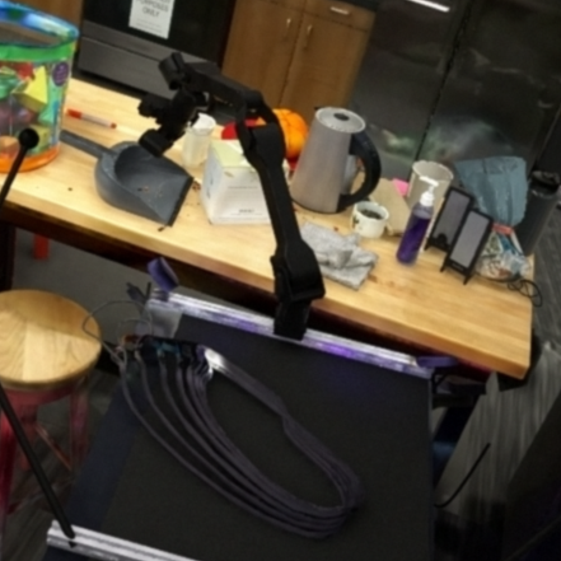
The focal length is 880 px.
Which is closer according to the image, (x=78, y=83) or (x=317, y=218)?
(x=317, y=218)

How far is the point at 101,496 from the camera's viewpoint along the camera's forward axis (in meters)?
1.370

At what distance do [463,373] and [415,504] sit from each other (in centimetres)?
46.3

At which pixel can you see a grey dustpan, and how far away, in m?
(118, 191), 1.906 m

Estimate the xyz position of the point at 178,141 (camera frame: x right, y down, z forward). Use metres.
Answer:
(-0.262, -0.358, 2.249)

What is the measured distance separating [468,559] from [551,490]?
393mm

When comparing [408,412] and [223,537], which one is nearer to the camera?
[223,537]

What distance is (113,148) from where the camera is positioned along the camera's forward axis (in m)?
2.003

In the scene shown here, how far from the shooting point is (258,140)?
5.398 feet

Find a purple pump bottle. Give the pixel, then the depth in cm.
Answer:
(416,229), 195.1 cm

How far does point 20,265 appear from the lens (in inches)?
128.78

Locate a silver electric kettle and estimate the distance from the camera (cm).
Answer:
(330,139), 201.7 cm

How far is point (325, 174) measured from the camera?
206.0 cm

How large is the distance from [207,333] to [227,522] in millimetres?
439

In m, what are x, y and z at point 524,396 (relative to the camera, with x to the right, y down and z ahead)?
(0.907, 0.428, 3.366)

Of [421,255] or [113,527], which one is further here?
[421,255]

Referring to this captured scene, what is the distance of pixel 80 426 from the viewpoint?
2.153 meters

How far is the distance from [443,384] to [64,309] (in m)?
0.921

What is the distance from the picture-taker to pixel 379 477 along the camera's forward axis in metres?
1.521

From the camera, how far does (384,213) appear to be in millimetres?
2085
